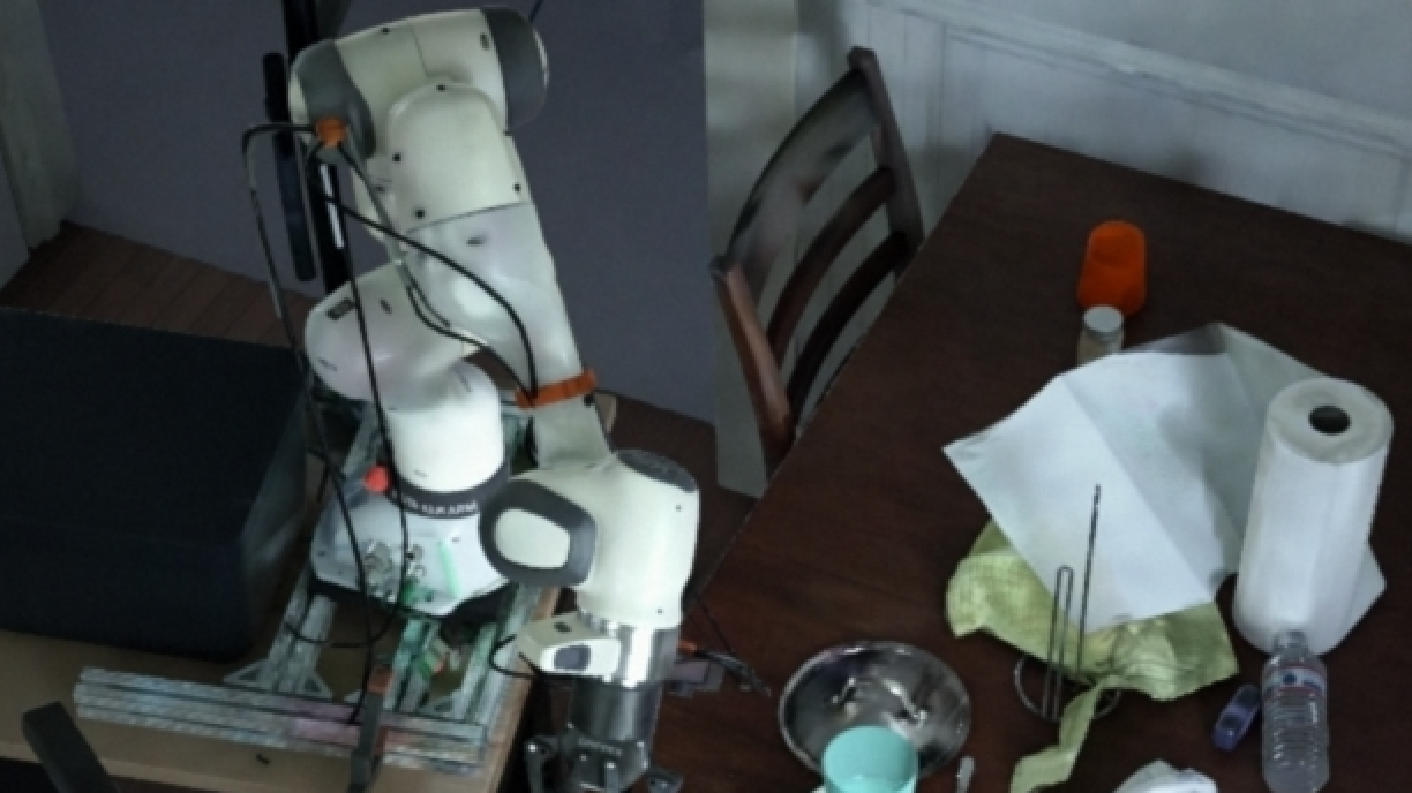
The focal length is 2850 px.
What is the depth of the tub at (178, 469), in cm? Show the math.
True size ≈ 33.2 cm
Edges: (66, 640), (111, 322)
Size in pixels = √((111 - 66)² + (640 - 322)²) = 321 px
Distance = focal length × true size / size in pixels = 2850 × 33.2 / 321 = 294.8 cm
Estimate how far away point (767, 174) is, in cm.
315.3
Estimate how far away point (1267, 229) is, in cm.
332.9
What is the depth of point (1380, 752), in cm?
283.9
